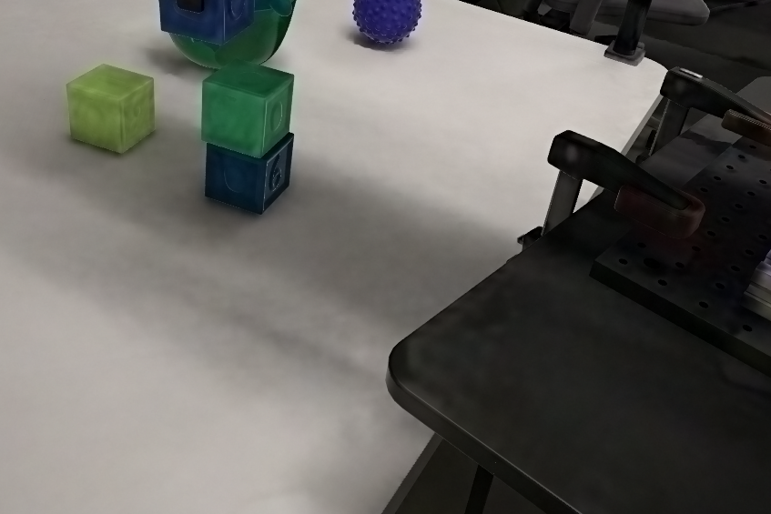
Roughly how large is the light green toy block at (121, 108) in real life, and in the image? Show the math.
Real size ≈ 7.4 cm
Opposite edges: (68, 110), (154, 107)
Size in the image = √((154 − 68)² + (110 − 107)²) = 86 px
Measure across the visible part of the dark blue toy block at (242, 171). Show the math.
Real size ≈ 7.4 cm
Opposite edges: (205, 170), (290, 173)
Size in the image = √((290 − 205)² + (173 − 170)²) = 85 px
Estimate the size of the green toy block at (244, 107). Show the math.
Real size ≈ 7.7 cm
Opposite edges: (202, 95), (290, 120)
Size in the image = √((290 − 202)² + (120 − 95)²) = 91 px
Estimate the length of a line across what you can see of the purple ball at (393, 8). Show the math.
Real size ≈ 8.3 cm
Opposite edges: (353, 6), (421, 10)
Size in the image = √((421 − 353)² + (10 − 6)²) = 68 px
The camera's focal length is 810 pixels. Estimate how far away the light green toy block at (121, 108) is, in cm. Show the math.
Depth = focal length × real size ÷ size in the image = 810 × 7.4 ÷ 86 = 69.7 cm
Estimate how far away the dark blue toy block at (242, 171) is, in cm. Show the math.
Depth = focal length × real size ÷ size in the image = 810 × 7.4 ÷ 85 = 70.5 cm
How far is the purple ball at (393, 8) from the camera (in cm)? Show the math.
Depth = focal length × real size ÷ size in the image = 810 × 8.3 ÷ 68 = 98.9 cm
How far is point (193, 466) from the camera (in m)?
0.454
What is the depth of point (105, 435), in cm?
46.4
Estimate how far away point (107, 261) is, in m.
0.591
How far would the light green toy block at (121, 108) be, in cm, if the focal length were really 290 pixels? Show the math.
Depth = focal length × real size ÷ size in the image = 290 × 7.4 ÷ 86 = 25.0 cm
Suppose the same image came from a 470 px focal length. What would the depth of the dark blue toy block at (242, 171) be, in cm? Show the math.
Depth = focal length × real size ÷ size in the image = 470 × 7.4 ÷ 85 = 40.9 cm
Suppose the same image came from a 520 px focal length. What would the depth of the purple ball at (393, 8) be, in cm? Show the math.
Depth = focal length × real size ÷ size in the image = 520 × 8.3 ÷ 68 = 63.5 cm
